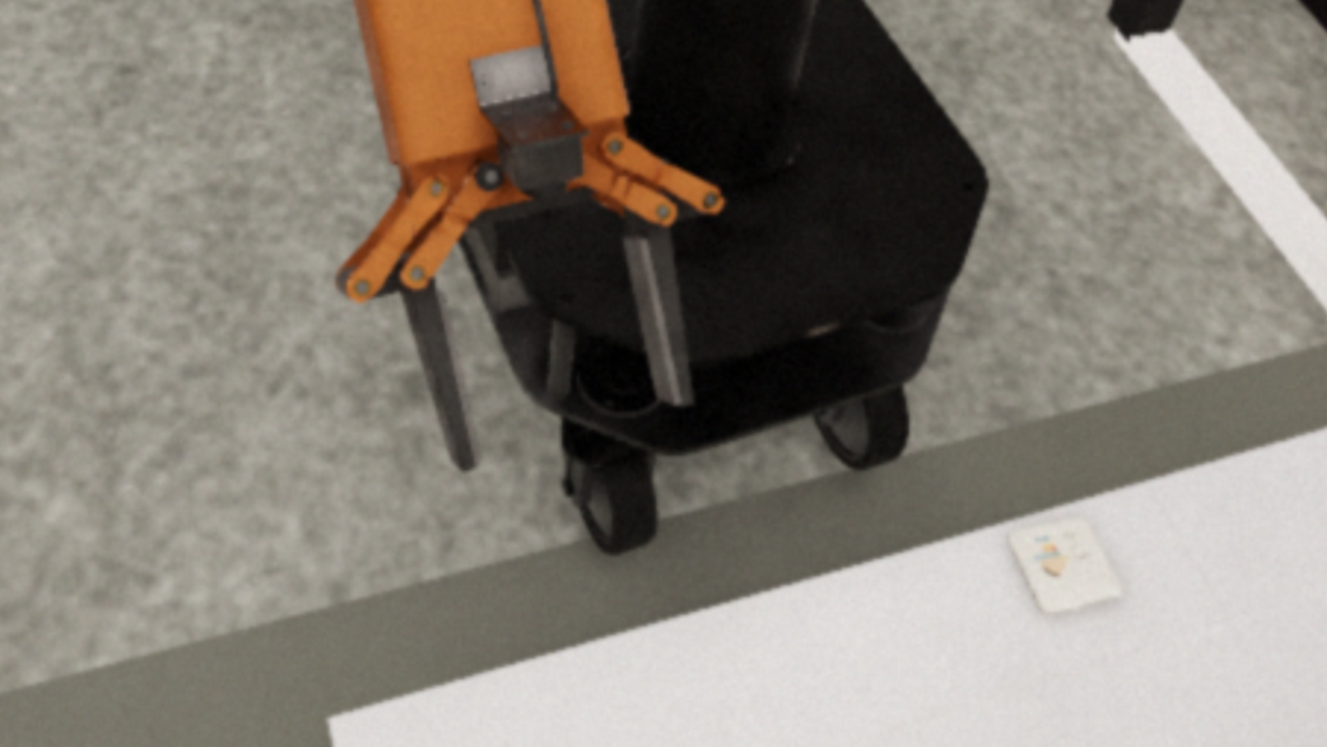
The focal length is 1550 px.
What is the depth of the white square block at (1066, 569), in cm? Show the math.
True span ≈ 5.6 cm
Endpoints: (1045, 523), (1083, 605)
Apparent span = √((1083 − 1045)² + (605 − 523)²) = 90 px
Depth = focal length × true span / apparent span = 1550 × 5.6 / 90 = 96.4 cm
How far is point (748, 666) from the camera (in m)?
0.919
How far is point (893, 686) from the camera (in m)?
0.920
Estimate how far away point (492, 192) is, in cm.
54.0
